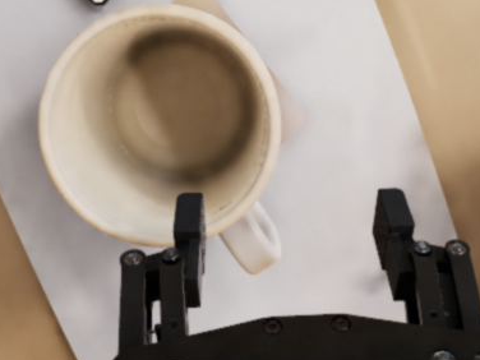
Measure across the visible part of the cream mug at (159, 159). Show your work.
Real span: about 8.5 cm
Edge pixels: (159, 4), (159, 247)
Apparent span = 247 - 4 = 243 px
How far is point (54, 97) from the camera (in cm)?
20.8
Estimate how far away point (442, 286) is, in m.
0.15
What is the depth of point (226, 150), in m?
0.28
